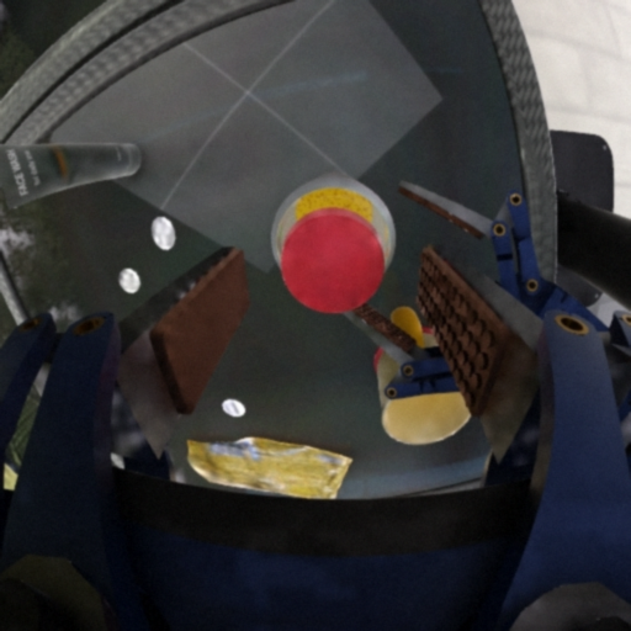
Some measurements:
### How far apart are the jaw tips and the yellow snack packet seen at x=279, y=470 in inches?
Around 16.6 inches to the yellow snack packet seen at x=279, y=470.

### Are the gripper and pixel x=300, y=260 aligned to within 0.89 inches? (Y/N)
Y

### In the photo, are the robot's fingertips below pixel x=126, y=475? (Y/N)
N.

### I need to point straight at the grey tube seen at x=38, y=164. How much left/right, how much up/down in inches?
Translate 7.9 inches left and 2.6 inches up.

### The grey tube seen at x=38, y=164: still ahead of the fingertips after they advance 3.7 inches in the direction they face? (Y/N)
N

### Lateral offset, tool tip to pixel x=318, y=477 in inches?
Estimate: 0.5 inches left.

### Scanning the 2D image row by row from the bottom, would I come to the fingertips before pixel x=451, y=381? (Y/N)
N.

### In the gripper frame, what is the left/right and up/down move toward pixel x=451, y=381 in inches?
Slide 2.7 inches right and 2.8 inches down.

